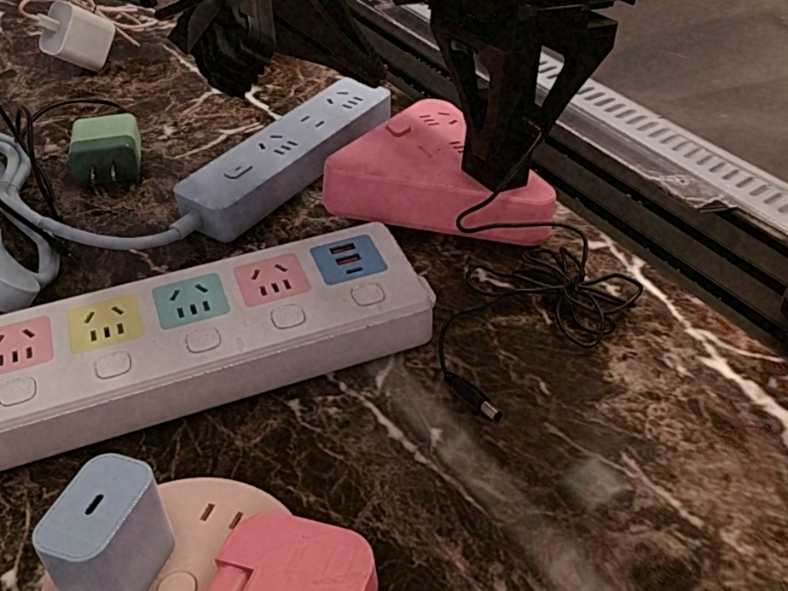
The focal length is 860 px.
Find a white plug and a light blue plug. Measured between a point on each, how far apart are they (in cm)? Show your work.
White plug: pixel (58, 37), depth ≈ 66.0 cm
Light blue plug: pixel (120, 496), depth ≈ 29.9 cm
Gap across the image ≈ 31.1 cm
Depth gap = 66.0 − 29.9 = 36.1 cm
Total distance = √(gap across the image² + depth gap²) = √(31.1² + 36.1²) = 47.6 cm
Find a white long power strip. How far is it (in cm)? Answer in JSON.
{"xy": [87, 361], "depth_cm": 40.4}
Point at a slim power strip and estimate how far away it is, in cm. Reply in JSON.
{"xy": [266, 155], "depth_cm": 54.7}
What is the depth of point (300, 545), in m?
0.31
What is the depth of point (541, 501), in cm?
38.0
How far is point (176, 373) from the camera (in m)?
0.40
